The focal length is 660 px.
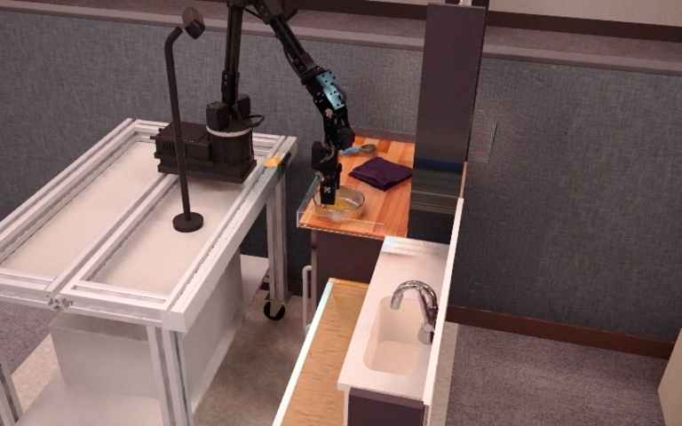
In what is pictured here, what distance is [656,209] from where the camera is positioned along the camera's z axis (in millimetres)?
1559

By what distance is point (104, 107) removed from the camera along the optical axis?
5.838 ft

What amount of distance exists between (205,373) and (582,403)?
2.993ft

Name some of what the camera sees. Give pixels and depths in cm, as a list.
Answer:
- dark purple folded towel (368, 172): 138.7 cm
- dark door (313, 239): 127.1 cm
- cupboard door (327, 291): 126.1 cm

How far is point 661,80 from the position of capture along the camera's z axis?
1409mm

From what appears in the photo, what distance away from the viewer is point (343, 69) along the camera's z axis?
5.134 feet

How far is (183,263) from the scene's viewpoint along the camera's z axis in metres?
1.199

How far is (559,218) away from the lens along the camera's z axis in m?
1.629

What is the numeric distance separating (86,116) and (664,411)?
163.9 cm

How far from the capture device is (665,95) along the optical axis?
1.422 meters

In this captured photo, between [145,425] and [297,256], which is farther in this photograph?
[297,256]

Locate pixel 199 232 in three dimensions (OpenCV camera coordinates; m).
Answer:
(-0.276, 0.037, 1.288)

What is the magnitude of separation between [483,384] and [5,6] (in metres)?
1.550

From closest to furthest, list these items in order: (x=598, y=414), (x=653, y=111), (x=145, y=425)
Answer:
(x=145, y=425), (x=653, y=111), (x=598, y=414)

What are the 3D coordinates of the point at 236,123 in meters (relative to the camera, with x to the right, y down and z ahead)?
(-0.213, -0.182, 1.349)

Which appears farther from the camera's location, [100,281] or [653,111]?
[653,111]

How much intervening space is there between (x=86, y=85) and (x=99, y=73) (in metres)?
0.059

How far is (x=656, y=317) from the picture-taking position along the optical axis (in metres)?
1.707
